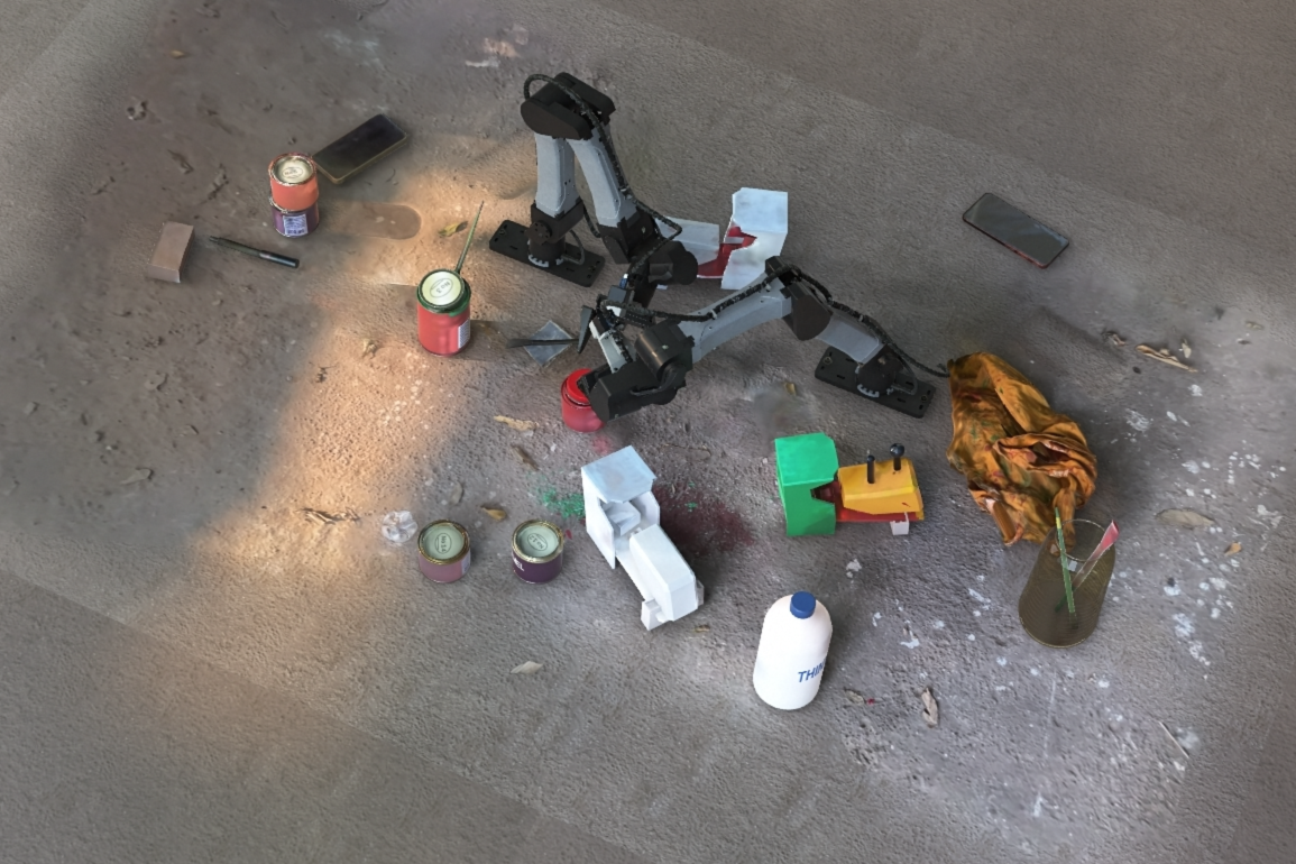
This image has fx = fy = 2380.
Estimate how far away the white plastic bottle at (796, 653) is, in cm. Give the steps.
Actual span ≈ 10.1 cm
Endpoints: (759, 646), (825, 660)
Span in pixels = √((825 − 759)² + (660 − 646)²) = 67 px
Distance from the camera = focal length × actual span / span in pixels = 2380 × 10.1 / 67 = 358.8 cm
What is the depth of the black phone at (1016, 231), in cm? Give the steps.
Actual span ≈ 18.4 cm
Endpoints: (972, 204), (1058, 256)
Span in pixels = √((1058 − 972)² + (256 − 204)²) = 100 px
Distance from the camera = focal length × actual span / span in pixels = 2380 × 18.4 / 100 = 437.9 cm
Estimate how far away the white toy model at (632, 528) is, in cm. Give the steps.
Actual span ≈ 27.3 cm
Endpoints: (602, 458), (671, 620)
Span in pixels = √((671 − 602)² + (620 − 458)²) = 176 px
Distance from the camera = focal length × actual span / span in pixels = 2380 × 27.3 / 176 = 369.2 cm
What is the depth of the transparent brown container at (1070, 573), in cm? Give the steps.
Actual span ≈ 21.7 cm
Endpoints: (1046, 646), (1088, 520)
Span in pixels = √((1088 − 1046)² + (646 − 520)²) = 133 px
Distance from the camera = focal length × actual span / span in pixels = 2380 × 21.7 / 133 = 388.3 cm
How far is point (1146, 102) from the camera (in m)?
4.49
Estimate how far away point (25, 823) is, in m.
3.44
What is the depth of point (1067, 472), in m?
3.87
